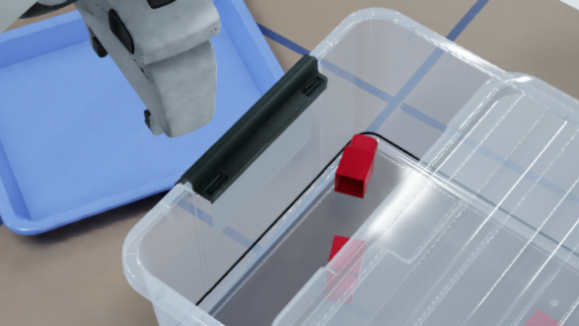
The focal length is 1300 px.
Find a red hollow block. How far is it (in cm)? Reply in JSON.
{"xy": [359, 150], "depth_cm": 133.2}
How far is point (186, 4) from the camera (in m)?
0.89
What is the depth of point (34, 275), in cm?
128.8
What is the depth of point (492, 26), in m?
1.48
